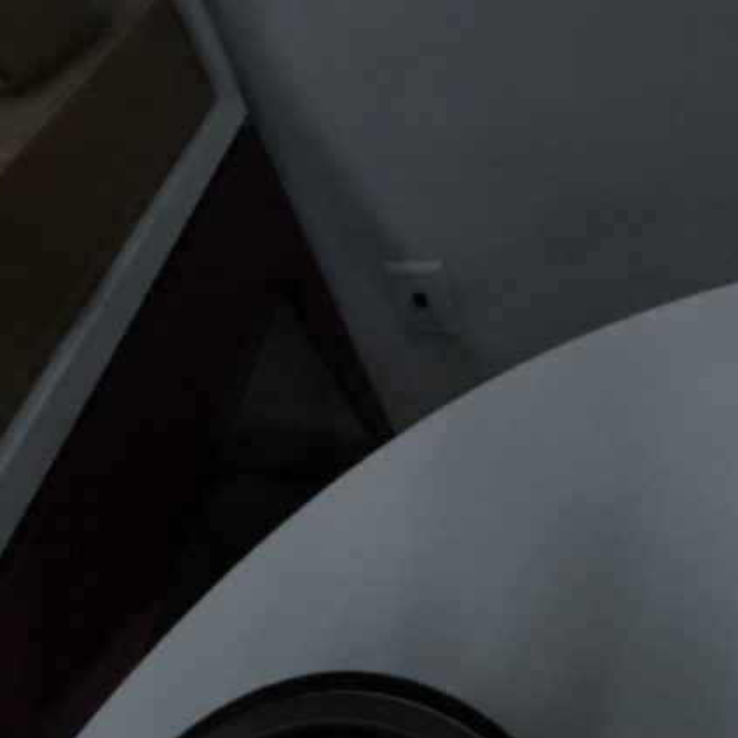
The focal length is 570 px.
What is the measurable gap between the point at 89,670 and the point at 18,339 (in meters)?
0.206

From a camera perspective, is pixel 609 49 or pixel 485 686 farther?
pixel 609 49

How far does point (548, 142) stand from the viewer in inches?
20.40

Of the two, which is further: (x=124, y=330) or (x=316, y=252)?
(x=316, y=252)

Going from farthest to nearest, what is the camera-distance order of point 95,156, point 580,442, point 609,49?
1. point 609,49
2. point 95,156
3. point 580,442

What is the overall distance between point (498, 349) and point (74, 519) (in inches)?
21.64

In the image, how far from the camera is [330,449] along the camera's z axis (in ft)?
3.538

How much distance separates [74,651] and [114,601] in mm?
37

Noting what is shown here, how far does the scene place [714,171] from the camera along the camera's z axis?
501 millimetres

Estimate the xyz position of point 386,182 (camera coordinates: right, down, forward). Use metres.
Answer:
(0.020, -0.185, 0.593)

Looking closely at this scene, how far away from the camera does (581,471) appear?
22.5 cm

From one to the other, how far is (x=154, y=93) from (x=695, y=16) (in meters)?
0.390

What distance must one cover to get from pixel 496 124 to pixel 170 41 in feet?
0.869

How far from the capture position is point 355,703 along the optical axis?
0.254 ft

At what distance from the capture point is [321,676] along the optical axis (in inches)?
3.53

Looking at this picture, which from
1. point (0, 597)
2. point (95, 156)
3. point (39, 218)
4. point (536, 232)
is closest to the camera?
point (0, 597)

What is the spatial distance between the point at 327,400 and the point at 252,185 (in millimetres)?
470

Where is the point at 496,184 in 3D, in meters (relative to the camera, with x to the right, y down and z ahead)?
(0.126, -0.177, 0.564)

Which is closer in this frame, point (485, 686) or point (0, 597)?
point (485, 686)

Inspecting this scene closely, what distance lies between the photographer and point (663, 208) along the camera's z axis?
0.541 m

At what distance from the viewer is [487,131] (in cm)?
52.5

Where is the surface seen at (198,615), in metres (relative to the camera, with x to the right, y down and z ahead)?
(-0.068, 0.099, 0.229)

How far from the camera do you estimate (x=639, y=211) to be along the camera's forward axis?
1.803 ft
